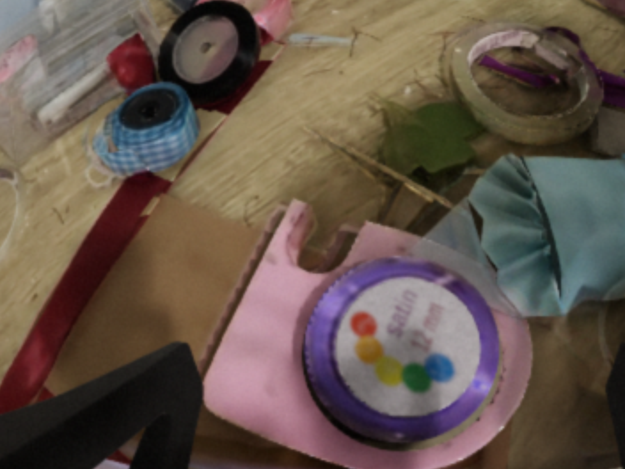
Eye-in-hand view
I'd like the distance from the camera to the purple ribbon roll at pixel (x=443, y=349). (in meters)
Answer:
about 0.143 meters
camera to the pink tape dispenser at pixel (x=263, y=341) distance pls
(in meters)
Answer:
about 0.173 meters
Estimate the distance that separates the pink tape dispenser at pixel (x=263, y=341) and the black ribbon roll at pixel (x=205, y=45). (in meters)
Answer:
about 0.193 meters
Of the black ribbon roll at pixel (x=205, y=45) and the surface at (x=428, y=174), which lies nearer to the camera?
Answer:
the surface at (x=428, y=174)
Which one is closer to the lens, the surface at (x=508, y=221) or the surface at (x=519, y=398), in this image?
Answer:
the surface at (x=519, y=398)
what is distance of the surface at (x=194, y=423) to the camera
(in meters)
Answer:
about 0.086 meters
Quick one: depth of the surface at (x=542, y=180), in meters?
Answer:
about 0.172 meters
